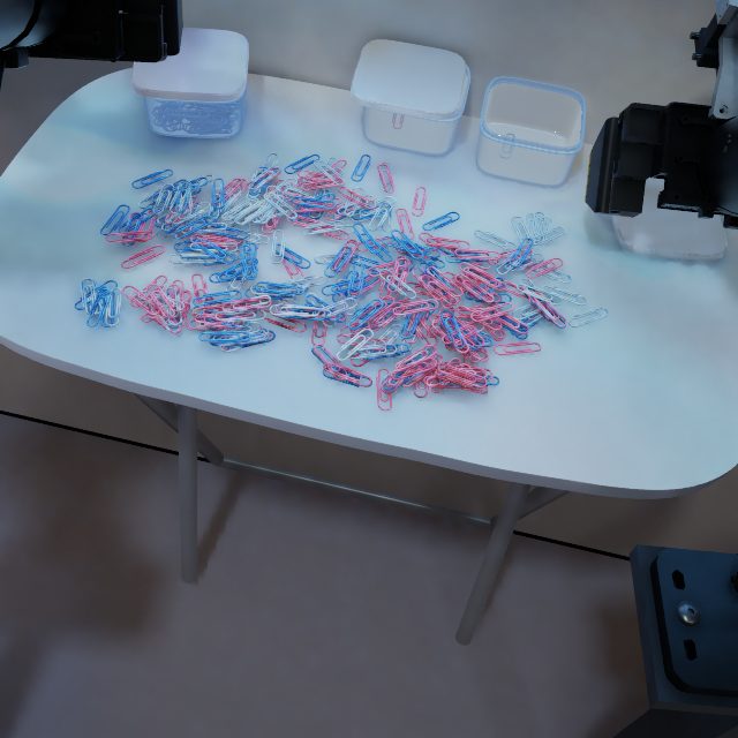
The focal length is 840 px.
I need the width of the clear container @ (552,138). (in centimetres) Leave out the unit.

7.5

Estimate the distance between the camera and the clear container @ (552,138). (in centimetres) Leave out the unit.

66.0

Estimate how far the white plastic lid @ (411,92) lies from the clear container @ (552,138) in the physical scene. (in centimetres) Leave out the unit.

12.7

